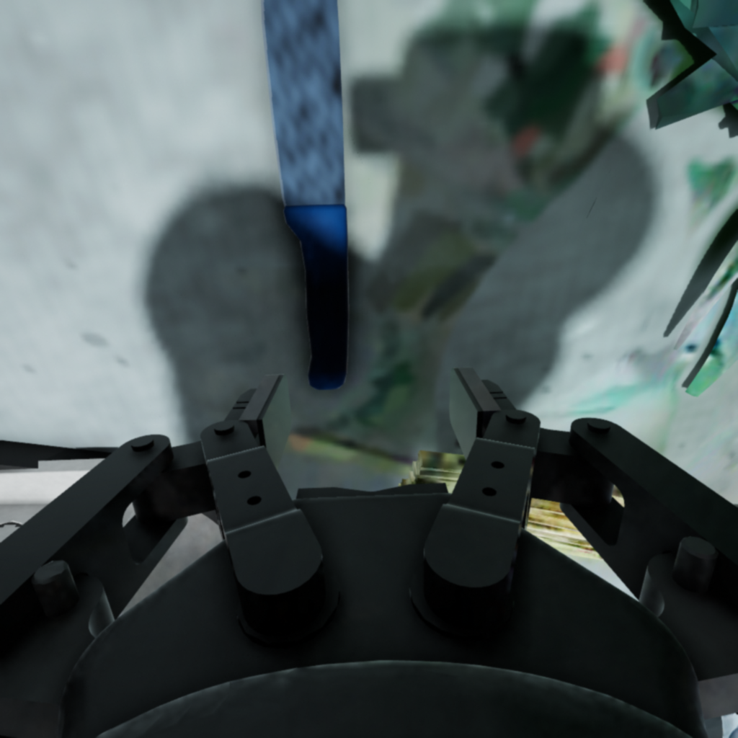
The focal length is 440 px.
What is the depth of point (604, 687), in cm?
5.2
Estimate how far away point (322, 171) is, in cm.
18.5
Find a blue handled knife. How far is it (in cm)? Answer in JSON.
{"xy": [306, 90], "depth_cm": 17.0}
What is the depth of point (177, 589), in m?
0.068
